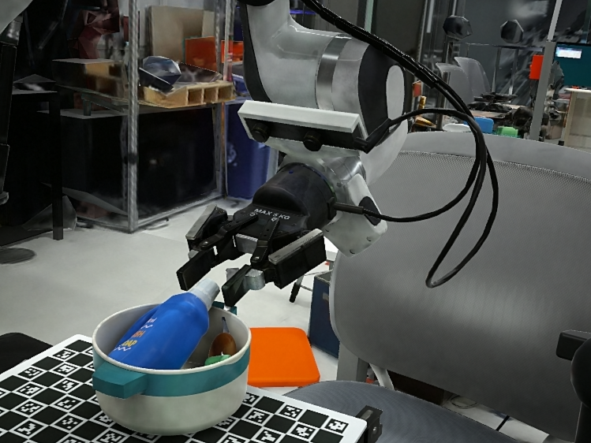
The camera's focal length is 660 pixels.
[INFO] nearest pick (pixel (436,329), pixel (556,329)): pixel (556,329)
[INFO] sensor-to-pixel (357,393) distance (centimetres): 114.1
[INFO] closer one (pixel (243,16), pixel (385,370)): pixel (243,16)
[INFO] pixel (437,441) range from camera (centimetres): 102.5
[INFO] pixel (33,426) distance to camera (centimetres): 49.9
